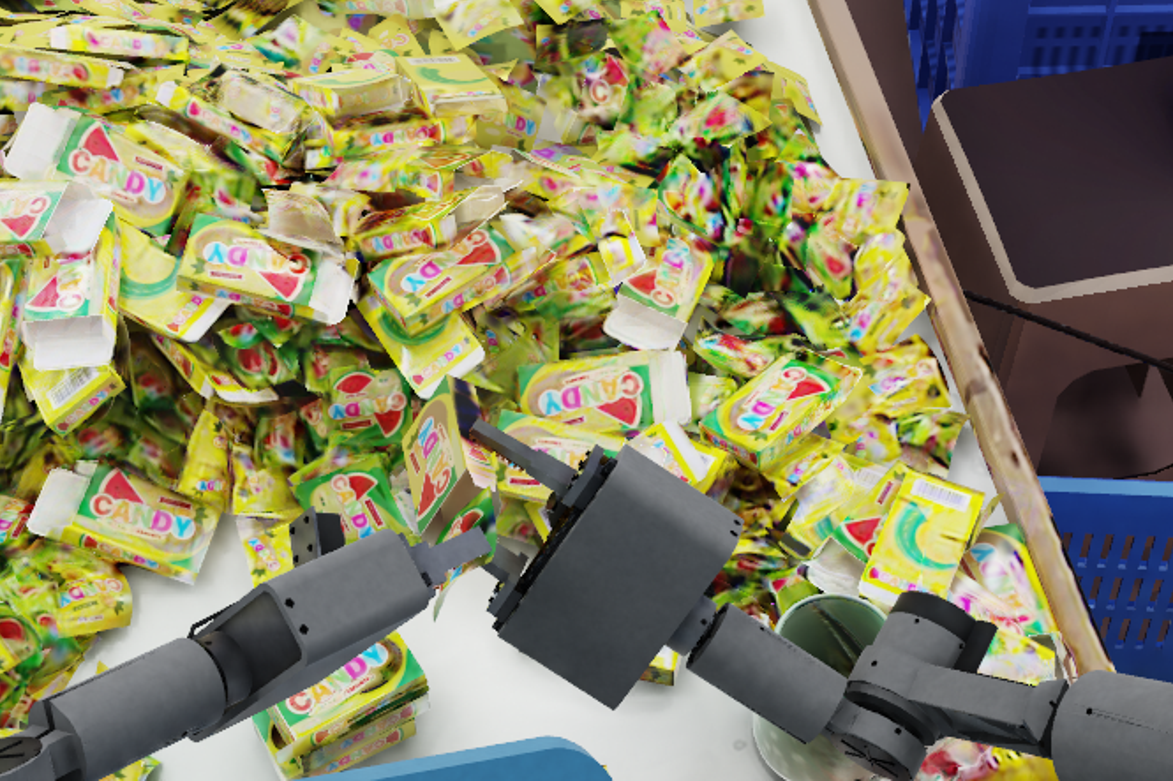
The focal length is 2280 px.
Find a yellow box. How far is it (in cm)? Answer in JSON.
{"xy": [949, 520], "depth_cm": 153.5}
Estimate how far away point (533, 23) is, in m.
1.861
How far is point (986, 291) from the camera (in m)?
2.060
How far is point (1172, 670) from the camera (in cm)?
211.7
